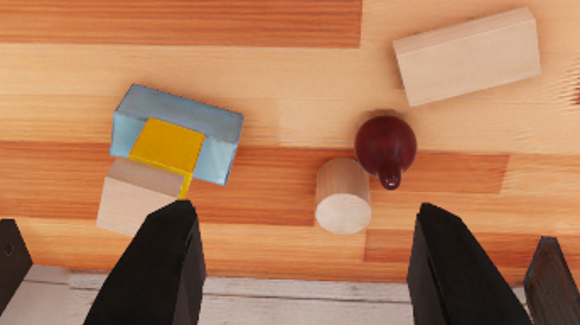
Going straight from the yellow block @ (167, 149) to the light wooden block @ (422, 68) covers 120 millimeters.
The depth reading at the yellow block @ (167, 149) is 227 millimeters.
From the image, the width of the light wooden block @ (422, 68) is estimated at 33 millimeters.
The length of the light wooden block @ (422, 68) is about 61 millimeters.
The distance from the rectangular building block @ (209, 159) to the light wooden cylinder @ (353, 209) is 77 millimeters.
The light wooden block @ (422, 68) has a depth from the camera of 234 millimeters.
